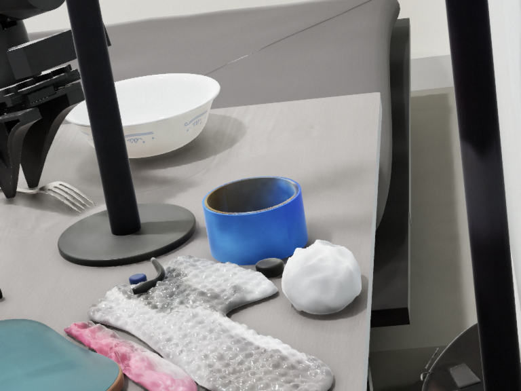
[request] Could you tell me the width of the white lumpy ball @ x=305, y=286, in cm?
[reply] 5.7
[request] Estimate the camera's range to the white lumpy ball @ x=305, y=286. (Unit: cm)
[reply] 102.3
[request] Who is nearer to the camera, the silver fork @ x=44, y=190 or the black curved rod @ x=144, y=286?
[reply] black curved rod
